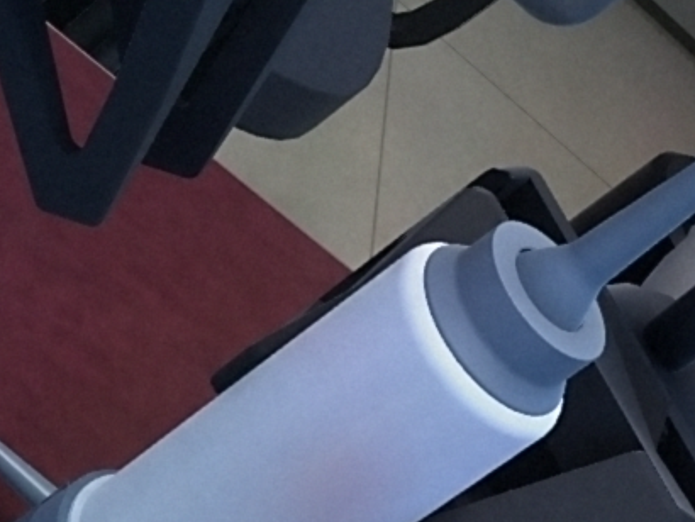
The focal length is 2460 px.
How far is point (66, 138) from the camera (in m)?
0.48
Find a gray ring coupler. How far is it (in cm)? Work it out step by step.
Position in the image: (461, 305)
Endpoints: (464, 246), (565, 384)
Size in pixels = sqrt((565 - 464)^2 + (384 - 246)^2) = 171 px
True size: about 3.2 cm
Depth = focal length * true size / size in pixels = 2460 * 3.2 / 171 = 46.0 cm
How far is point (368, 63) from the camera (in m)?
1.64
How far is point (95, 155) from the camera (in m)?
0.47
